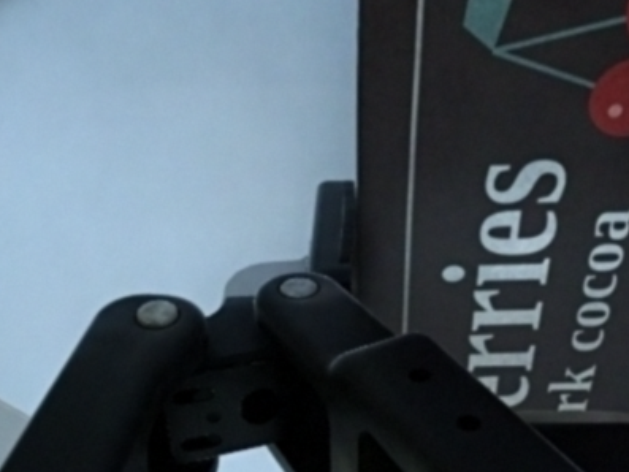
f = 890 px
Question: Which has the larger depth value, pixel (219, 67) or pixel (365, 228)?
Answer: Pixel (219, 67)

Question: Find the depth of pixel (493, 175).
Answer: Approximately 13.5 cm

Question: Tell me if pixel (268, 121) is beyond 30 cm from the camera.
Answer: No

